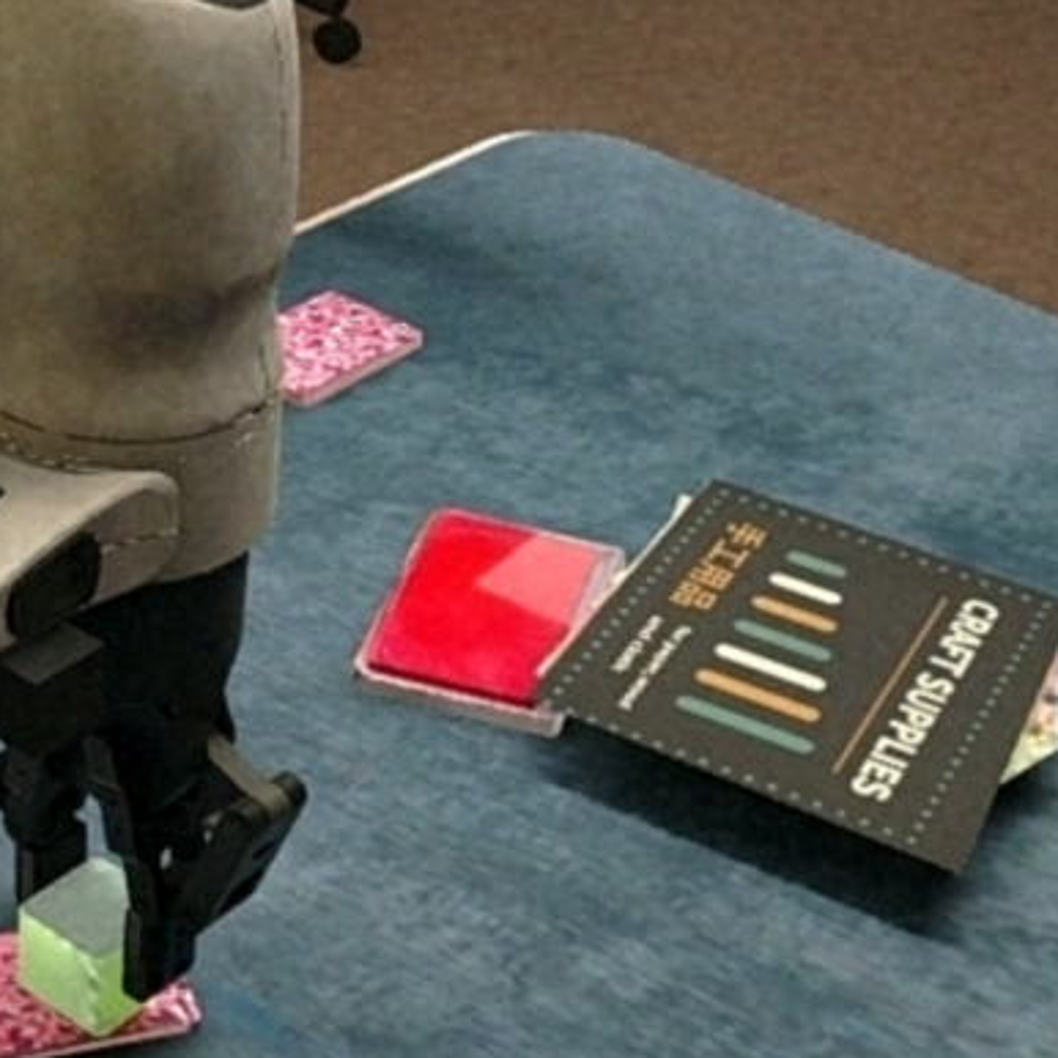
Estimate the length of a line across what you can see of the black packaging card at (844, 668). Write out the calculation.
True span ≈ 17.3 cm
Edge pixels: (625, 579), (1019, 740)
Apparent span = √((1019 − 625)² + (740 − 579)²) = 426 px
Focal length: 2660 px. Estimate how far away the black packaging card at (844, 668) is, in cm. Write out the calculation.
Depth = focal length × true span ÷ apparent span = 2660 × 17.3 ÷ 426 = 108.0 cm
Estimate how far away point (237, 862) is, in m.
0.773
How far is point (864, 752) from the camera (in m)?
1.004
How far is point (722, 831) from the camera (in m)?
1.002
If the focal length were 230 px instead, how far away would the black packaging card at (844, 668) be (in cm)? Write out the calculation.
Depth = focal length × true span ÷ apparent span = 230 × 17.3 ÷ 426 = 9.3 cm
